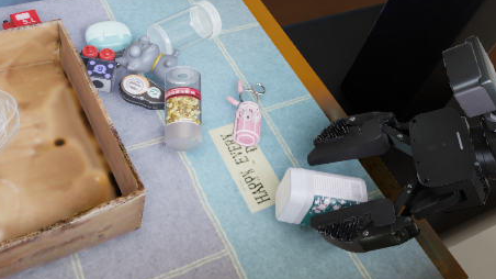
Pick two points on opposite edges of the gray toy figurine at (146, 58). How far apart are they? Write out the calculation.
Actual size ≈ 4.0 cm
Endpoints: (141, 73), (153, 44)
Size in the image = √((153 − 141)² + (73 − 44)²) = 31 px
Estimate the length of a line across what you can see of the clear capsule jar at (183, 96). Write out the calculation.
Actual size ≈ 4.3 cm
Endpoints: (164, 96), (201, 96)
Size in the image = 201 − 164 = 37 px
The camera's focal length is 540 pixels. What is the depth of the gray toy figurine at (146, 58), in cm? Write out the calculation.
Depth = focal length × actual size / size in the image = 540 × 4.0 / 31 = 69.7 cm
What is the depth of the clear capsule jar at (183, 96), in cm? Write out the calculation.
Depth = focal length × actual size / size in the image = 540 × 4.3 / 37 = 62.8 cm
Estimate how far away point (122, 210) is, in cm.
50.3
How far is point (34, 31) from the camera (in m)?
0.617
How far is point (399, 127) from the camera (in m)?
0.542
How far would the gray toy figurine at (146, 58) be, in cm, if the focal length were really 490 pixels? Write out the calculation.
Depth = focal length × actual size / size in the image = 490 × 4.0 / 31 = 63.2 cm
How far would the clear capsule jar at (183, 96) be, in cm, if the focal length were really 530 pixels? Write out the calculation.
Depth = focal length × actual size / size in the image = 530 × 4.3 / 37 = 61.6 cm
